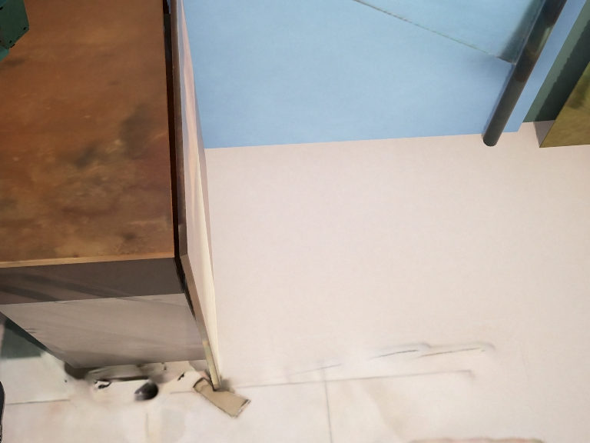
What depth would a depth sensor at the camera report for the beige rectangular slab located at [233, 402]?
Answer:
I'd say 5.9 feet.
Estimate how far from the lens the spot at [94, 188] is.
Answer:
3.9 feet.
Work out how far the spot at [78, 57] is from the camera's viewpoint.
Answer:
4.2 feet.
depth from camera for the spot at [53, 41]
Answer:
Estimated at 4.2 feet.
